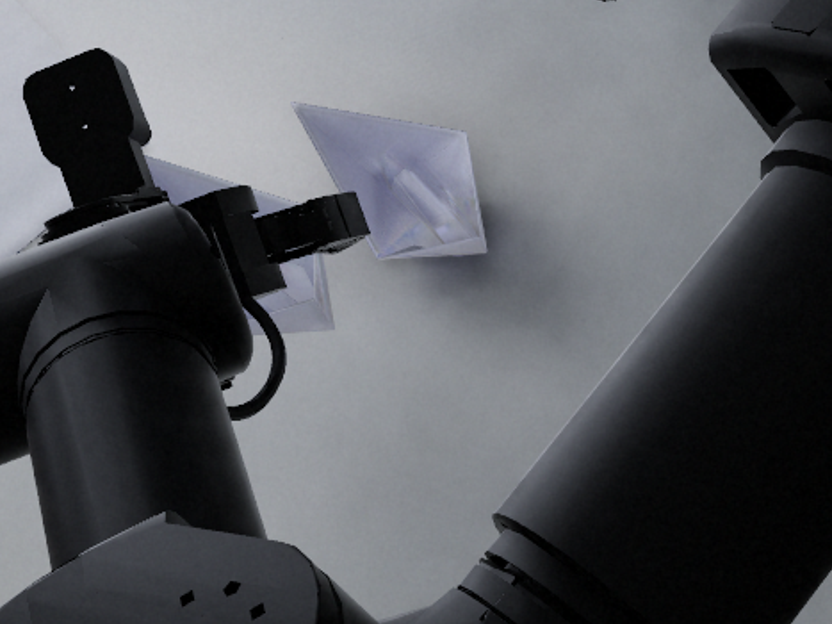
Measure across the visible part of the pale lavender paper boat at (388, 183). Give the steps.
Real span: about 8.5 cm
Endpoints: (386, 118), (392, 258)
Span in the image = sqrt((392 - 386)^2 + (258 - 118)^2) = 140 px
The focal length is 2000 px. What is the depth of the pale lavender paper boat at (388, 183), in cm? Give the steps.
Depth = focal length * real span / span in the image = 2000 * 8.5 / 140 = 121.4 cm
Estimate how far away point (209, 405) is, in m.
0.72
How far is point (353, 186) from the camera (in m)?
1.22
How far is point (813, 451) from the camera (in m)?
0.55
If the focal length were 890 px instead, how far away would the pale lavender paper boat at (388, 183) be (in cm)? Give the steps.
Depth = focal length * real span / span in the image = 890 * 8.5 / 140 = 54.0 cm
